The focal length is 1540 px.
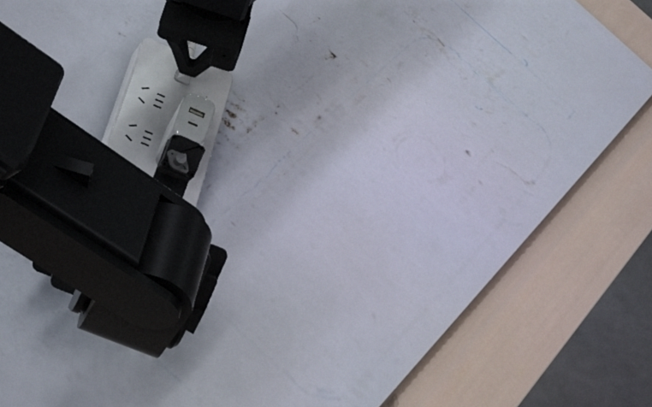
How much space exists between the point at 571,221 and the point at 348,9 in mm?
292

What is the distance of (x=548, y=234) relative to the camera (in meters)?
1.44

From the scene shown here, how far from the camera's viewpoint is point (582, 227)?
57.62 inches

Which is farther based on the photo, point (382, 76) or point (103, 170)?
point (382, 76)

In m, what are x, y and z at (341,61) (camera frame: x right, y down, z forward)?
(0.015, -0.132, 1.426)

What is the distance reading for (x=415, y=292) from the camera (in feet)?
4.33

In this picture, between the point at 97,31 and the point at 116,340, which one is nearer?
the point at 116,340

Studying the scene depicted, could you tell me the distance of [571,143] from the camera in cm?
149.3

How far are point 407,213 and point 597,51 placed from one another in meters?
0.34

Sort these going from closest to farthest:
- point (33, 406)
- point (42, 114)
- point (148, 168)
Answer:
point (42, 114)
point (33, 406)
point (148, 168)

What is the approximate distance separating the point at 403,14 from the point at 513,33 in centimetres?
12.4

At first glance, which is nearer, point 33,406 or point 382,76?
point 33,406

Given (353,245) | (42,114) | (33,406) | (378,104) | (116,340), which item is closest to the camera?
(42,114)

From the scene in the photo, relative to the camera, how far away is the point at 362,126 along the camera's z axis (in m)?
1.39

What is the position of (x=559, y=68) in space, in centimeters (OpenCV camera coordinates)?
(23.3, -13.5, 154.1)

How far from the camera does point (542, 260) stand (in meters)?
1.42

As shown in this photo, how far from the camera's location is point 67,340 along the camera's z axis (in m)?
1.16

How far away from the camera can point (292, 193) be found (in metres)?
1.32

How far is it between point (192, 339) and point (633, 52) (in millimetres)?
660

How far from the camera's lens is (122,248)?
0.94 metres

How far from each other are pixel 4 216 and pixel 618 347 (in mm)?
1589

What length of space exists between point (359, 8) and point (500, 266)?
289 millimetres

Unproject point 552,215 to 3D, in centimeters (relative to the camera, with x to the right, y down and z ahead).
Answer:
(21.4, 1.1, 145.6)
